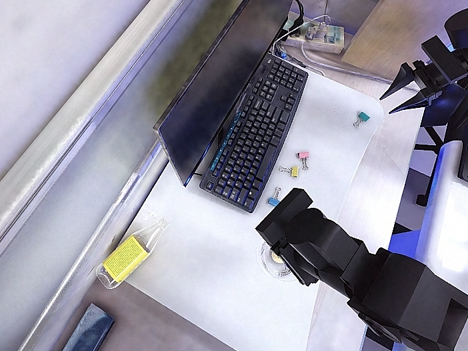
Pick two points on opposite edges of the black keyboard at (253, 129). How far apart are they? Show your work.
Real size ≈ 15.0 cm
Opposite edges: (232, 119), (283, 144)
Apparent size = sqrt((283 - 232)^2 + (144 - 119)^2) = 57 px
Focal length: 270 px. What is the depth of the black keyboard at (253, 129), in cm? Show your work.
Depth = focal length * real size / apparent size = 270 * 15.0 / 57 = 71.1 cm
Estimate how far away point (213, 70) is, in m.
0.367
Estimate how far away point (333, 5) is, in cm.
88.1
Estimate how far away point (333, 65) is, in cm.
88.4
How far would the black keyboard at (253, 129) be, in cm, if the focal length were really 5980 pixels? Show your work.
Depth = focal length * real size / apparent size = 5980 * 15.0 / 57 = 1573.7 cm
